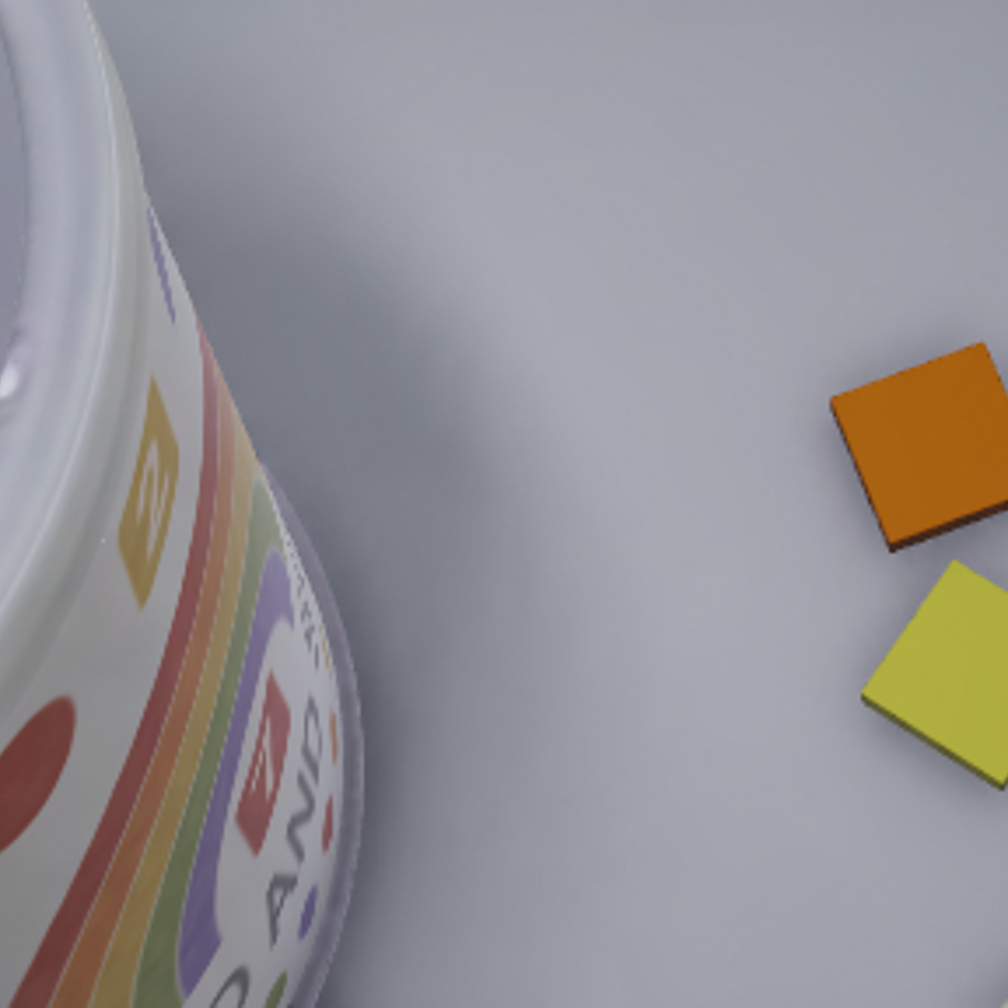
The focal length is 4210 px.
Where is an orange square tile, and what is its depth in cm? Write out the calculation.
Pixel: (925, 435)
Edges: (907, 367), (966, 524)
Size in the image = √((966 - 907)² + (524 - 367)²) = 168 px
True size ≈ 2.7 cm
Depth = focal length × true size / size in the image = 4210 × 2.7 / 168 = 67.7 cm
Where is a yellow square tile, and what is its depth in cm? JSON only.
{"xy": [999, 652], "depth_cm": 63.8}
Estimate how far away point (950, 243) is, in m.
0.666
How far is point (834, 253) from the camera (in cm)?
66.8
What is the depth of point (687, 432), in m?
0.660
